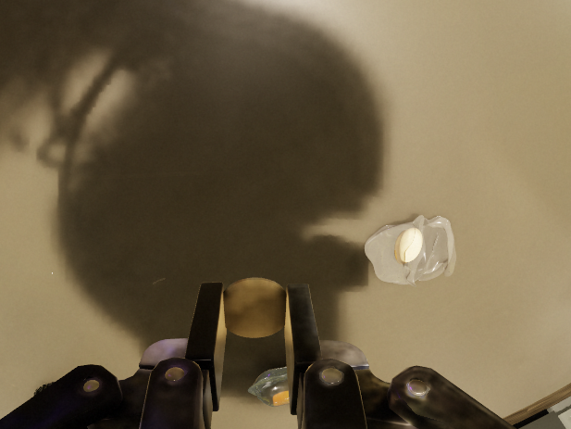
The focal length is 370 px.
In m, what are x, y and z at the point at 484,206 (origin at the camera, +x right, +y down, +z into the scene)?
(0.147, -0.006, 0.244)

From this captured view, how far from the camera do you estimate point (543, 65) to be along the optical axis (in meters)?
0.208

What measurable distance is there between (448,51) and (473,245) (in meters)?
0.142

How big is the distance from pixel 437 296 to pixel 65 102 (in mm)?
302

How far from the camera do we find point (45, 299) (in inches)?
9.71

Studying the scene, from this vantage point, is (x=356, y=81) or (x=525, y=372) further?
(x=525, y=372)

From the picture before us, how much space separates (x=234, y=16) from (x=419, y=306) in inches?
9.59

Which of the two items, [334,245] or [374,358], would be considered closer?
[334,245]

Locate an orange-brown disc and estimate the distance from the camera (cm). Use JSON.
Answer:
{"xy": [259, 305], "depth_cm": 11.5}

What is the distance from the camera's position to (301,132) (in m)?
0.217

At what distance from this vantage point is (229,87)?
203 mm

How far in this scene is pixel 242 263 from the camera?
0.806 feet

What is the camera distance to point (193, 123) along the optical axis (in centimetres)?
20.9

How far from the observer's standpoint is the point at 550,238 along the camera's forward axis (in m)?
0.261

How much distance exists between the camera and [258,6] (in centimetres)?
18.7

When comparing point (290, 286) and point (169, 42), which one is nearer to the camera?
point (290, 286)

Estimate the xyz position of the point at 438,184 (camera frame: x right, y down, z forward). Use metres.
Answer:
(0.104, -0.020, 0.235)

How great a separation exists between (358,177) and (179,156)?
0.370ft

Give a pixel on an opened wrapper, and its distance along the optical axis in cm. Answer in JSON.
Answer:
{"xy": [391, 238], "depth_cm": 23.2}
